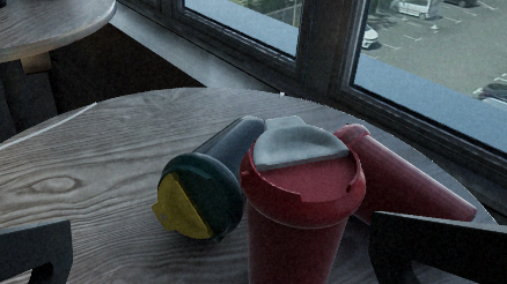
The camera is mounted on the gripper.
- The red cup at (323, 174) closer than 20cm to the fingertips? Return a boolean.
- true
- I need the offset from my fingertips to the spot at (19, 282) along my own left/right, up/down and forward/back axes. Tell me briefly.
- 17.3cm to the left, 15.5cm down and 20.6cm forward.
- From the TCP, which is closer: the spot at (166, 196) or the spot at (308, 136)? Tell me briefly.
- Closest is the spot at (308, 136).
